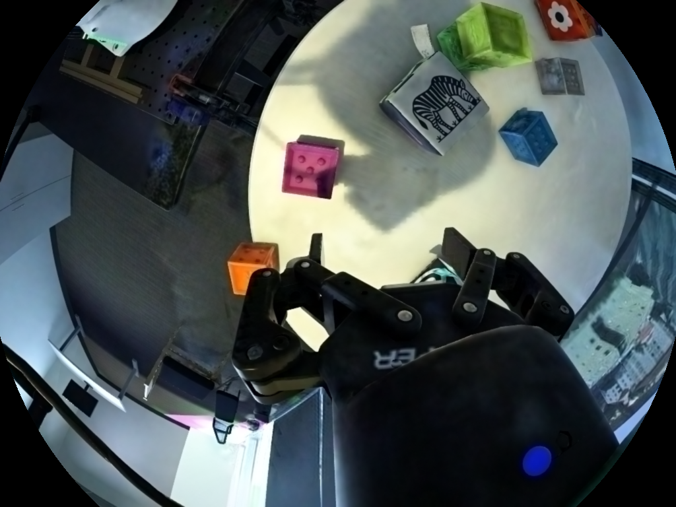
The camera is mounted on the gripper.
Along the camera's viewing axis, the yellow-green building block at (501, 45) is 12.2 cm out.
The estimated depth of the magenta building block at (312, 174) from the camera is 24.2 cm.
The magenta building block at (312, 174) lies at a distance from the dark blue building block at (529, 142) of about 27.6 cm.
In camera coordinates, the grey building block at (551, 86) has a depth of 18.7 cm.
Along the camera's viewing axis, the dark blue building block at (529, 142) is 21.2 cm out.
